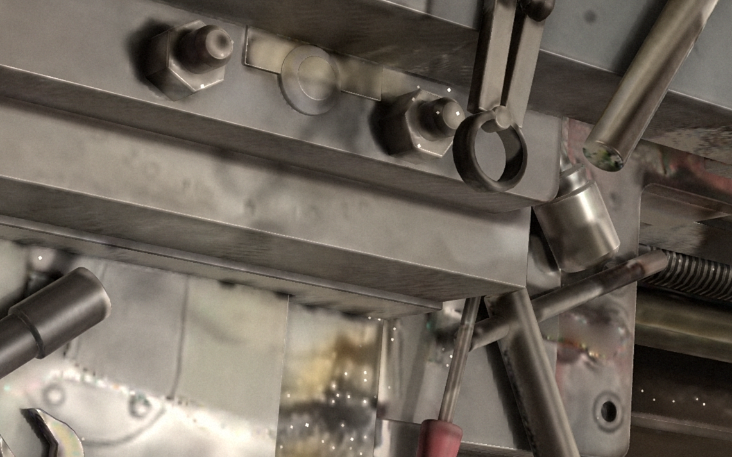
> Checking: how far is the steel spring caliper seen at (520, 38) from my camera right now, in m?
about 0.506 m
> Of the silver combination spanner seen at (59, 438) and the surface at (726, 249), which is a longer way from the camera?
the surface at (726, 249)
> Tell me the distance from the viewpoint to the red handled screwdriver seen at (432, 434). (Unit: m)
about 0.667 m
